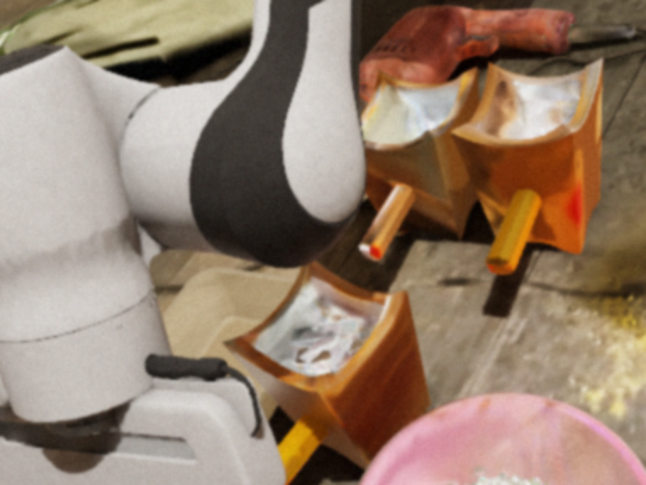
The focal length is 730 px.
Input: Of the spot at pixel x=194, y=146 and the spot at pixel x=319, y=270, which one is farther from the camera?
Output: spot at pixel x=319, y=270
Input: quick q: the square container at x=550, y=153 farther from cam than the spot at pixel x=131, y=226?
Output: yes
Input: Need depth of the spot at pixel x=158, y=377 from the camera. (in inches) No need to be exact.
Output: 15
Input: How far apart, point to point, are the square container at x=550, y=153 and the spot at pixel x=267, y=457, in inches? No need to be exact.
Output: 12
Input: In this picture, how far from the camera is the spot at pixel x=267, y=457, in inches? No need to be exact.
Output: 15
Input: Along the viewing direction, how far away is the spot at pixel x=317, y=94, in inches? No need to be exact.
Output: 14
